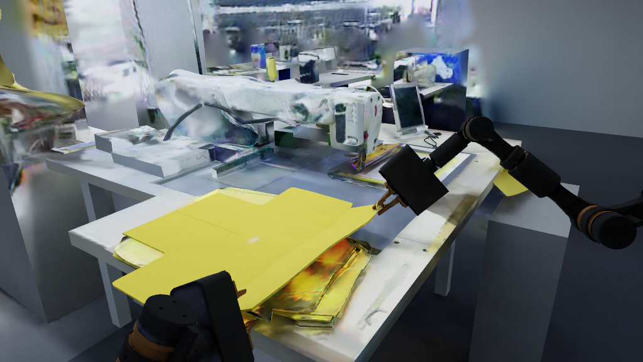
Which is further off, the display screen seen at (405, 102) or the yellow sheet seen at (262, 262)?
=> the display screen
is the spot at (328, 85) closer than 1 m to the camera
Yes or no?
=> no
Give me the range from the camera to the spot at (88, 185).
=> 1.69 m
